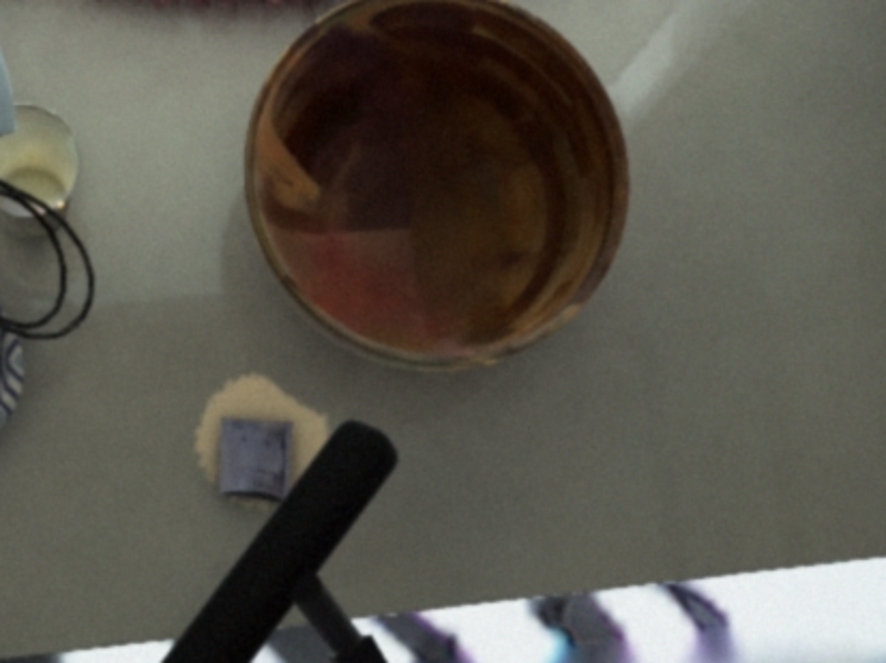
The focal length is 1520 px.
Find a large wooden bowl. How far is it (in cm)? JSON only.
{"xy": [447, 241], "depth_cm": 129.5}
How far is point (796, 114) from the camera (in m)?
1.35
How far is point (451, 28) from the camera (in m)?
1.22
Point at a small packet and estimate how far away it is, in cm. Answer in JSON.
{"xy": [269, 462], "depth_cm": 125.5}
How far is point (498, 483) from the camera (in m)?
1.29
